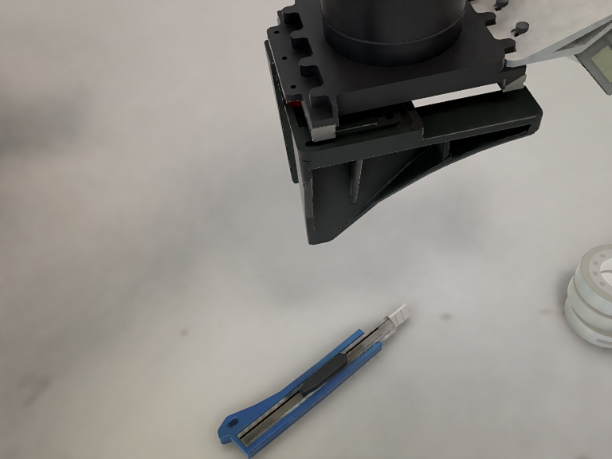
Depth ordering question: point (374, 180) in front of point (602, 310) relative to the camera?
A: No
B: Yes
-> B
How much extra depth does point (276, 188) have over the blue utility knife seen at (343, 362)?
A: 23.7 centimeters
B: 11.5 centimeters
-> B
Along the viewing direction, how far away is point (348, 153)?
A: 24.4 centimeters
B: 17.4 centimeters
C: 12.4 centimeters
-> A
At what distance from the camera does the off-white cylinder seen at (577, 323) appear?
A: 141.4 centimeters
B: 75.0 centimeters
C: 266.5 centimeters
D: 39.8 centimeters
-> D
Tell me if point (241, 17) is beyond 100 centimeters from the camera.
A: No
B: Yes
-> A
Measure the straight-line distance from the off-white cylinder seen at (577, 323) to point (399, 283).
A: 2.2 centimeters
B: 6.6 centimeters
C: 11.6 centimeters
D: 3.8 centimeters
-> C
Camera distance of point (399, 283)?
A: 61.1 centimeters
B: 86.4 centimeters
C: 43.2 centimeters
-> C
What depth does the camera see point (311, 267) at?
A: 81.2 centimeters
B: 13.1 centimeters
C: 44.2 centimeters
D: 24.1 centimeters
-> C
